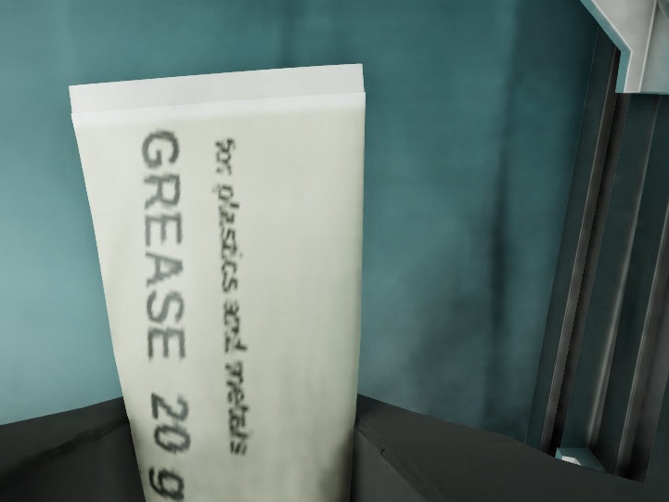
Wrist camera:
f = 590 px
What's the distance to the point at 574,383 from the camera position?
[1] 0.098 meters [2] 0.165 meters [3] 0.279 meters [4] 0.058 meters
[1]
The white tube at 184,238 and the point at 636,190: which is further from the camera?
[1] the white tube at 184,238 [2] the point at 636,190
[2]
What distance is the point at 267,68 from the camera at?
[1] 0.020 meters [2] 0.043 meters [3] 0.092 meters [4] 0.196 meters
[3]
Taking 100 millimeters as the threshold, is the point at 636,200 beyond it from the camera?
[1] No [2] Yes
[1]
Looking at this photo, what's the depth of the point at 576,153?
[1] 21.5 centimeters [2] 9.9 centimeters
[2]
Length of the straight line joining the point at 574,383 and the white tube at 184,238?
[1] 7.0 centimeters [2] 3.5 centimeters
[1]
